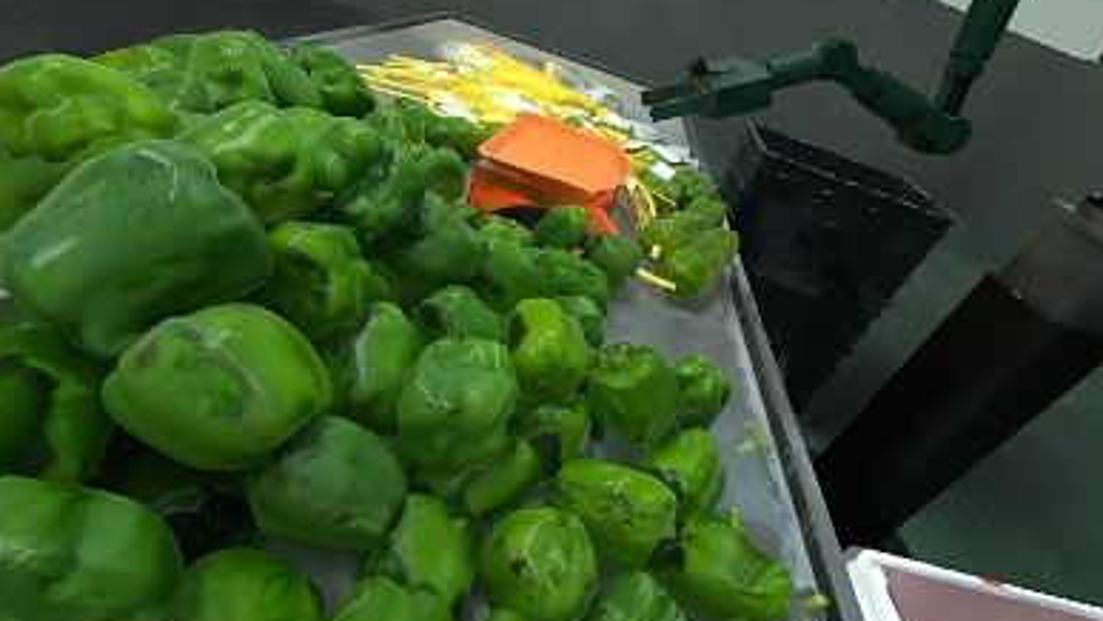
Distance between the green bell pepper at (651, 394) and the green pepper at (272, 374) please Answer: About 28.7 cm apart.
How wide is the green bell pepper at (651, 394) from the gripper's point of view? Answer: My estimate is 8.8 cm.
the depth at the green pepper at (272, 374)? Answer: Maybe 23.8 cm.
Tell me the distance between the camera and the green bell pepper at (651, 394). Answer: It's 43.1 cm away.
